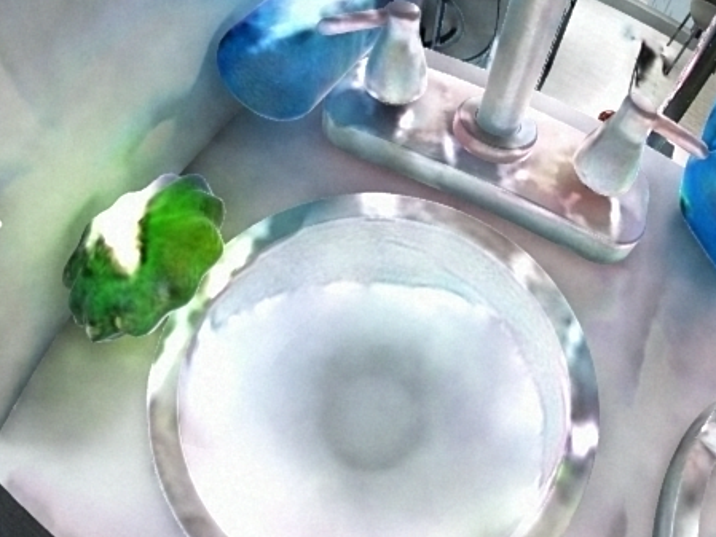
> Is distance camera to the surface at column 673, row 466 smaller than 70 mm?
No
> Tell me the distance between the surface at column 311, row 133 and the surface at column 673, row 466.
213 mm
> Please estimate how far the surface at column 314, row 231 lies from the surface at column 554, row 153.
111 mm
> Is the surface at column 554, row 153 more in the foreground than the surface at column 396, row 16?
No
> Distance between the surface at column 327, row 330 and the surface at column 396, row 16 please
143 mm
> The surface at column 662, row 263 is how far from the camera?
188 mm
> For this photo, is the surface at column 327, row 330 or the surface at column 314, row 231 closer to the camera?
The surface at column 314, row 231
> What's the distance to the surface at column 311, row 133 from the camera position?
218 mm
